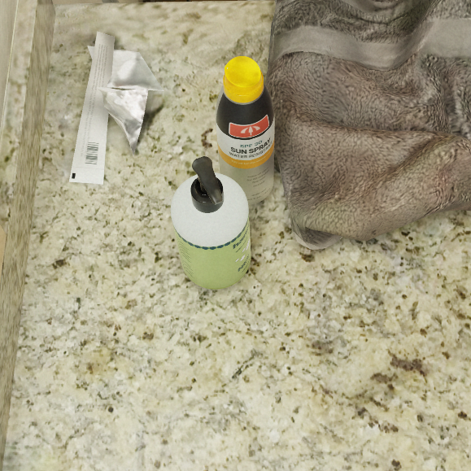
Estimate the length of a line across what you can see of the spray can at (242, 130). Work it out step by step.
Physical span ≈ 5.0 cm
Edge pixels: (216, 130), (273, 130)
Apparent span = 273 - 216 = 57 px
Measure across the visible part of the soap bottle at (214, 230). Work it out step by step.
Physical span ≈ 6.5 cm
Edge pixels: (175, 236), (249, 226)
Apparent span = sqrt((249 - 175)^2 + (236 - 226)^2) = 75 px
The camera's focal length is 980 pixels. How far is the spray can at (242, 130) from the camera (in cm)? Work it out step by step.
Distance from the camera = focal length * physical span / apparent span = 980 * 5.0 / 57 = 86.0 cm
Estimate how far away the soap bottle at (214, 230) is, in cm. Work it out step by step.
Distance from the camera = focal length * physical span / apparent span = 980 * 6.5 / 75 = 84.9 cm
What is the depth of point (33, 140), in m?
0.979
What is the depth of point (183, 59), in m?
1.038
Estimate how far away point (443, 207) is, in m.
0.888
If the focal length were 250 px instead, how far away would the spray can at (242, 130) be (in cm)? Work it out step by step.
Distance from the camera = focal length * physical span / apparent span = 250 * 5.0 / 57 = 21.9 cm
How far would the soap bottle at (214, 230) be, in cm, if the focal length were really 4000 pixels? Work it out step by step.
Distance from the camera = focal length * physical span / apparent span = 4000 * 6.5 / 75 = 346.7 cm
